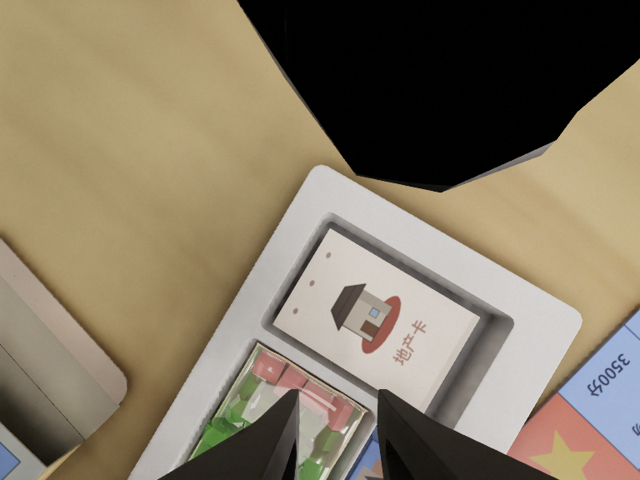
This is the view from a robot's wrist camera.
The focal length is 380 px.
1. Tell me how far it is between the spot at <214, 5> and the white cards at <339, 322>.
approx. 0.14 m
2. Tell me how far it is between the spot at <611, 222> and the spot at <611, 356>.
approx. 0.05 m
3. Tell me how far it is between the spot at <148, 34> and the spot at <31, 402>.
approx. 0.17 m
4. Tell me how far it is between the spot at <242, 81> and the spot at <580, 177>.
approx. 0.15 m
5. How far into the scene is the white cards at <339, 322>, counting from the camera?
approx. 0.14 m
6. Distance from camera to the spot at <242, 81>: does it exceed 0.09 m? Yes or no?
yes
